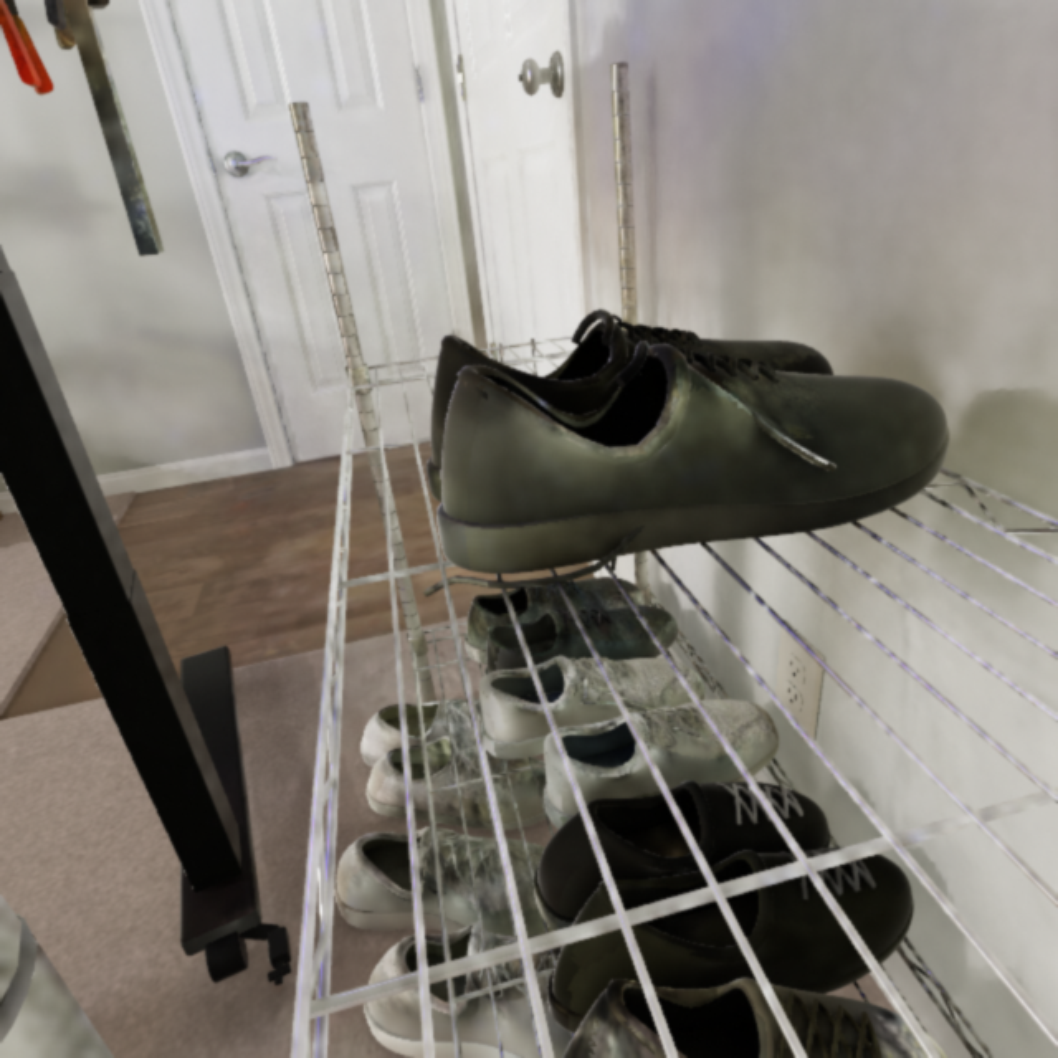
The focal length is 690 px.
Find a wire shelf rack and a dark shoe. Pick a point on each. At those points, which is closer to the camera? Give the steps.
Wire shelf rack: at (311, 1007), depth ≈ 19.2 cm
Dark shoe: at (678, 427), depth ≈ 34.7 cm
Compare the depths: 19.2 < 34.7
Closer to the camera: wire shelf rack
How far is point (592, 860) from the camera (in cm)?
60.8
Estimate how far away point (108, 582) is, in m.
0.648
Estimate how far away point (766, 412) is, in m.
0.373
